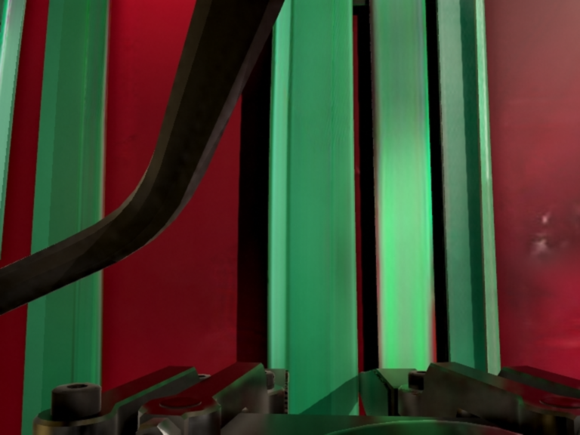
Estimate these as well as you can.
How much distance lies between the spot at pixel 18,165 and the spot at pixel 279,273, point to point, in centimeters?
10.9
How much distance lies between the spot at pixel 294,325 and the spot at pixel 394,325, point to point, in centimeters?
3.4
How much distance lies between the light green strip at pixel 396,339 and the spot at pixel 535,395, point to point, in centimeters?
10.6
